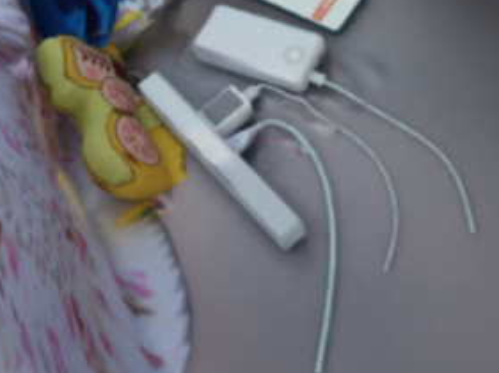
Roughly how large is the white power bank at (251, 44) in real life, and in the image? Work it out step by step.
Real size: about 15.5 cm
Opposite edges: (200, 28), (317, 66)
Size in pixels = sqrt((317 - 200)^2 + (66 - 28)^2) = 123 px
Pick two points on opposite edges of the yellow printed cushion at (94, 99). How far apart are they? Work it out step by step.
Real size: about 21.3 cm
Opposite edges: (51, 37), (159, 193)
Size in pixels = sqrt((159 - 51)^2 + (193 - 37)^2) = 190 px
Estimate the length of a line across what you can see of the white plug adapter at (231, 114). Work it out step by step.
Real size: about 4.4 cm
Opposite edges: (214, 97), (241, 124)
Size in pixels = sqrt((241 - 214)^2 + (124 - 97)^2) = 38 px
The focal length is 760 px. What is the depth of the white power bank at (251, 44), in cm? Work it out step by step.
Distance = focal length * real size / size in pixels = 760 * 15.5 / 123 = 95.8 cm
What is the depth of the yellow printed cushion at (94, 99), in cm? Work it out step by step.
Distance = focal length * real size / size in pixels = 760 * 21.3 / 190 = 85.2 cm
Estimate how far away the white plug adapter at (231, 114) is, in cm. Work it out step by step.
Distance = focal length * real size / size in pixels = 760 * 4.4 / 38 = 88.0 cm
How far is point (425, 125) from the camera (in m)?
0.868
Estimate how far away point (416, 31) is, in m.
0.917
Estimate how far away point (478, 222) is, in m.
0.816
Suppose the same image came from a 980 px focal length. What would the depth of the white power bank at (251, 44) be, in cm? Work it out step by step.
Distance = focal length * real size / size in pixels = 980 * 15.5 / 123 = 123.5 cm
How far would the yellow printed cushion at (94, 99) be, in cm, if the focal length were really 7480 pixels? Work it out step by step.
Distance = focal length * real size / size in pixels = 7480 * 21.3 / 190 = 838.5 cm
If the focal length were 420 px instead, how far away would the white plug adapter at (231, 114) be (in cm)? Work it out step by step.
Distance = focal length * real size / size in pixels = 420 * 4.4 / 38 = 48.6 cm
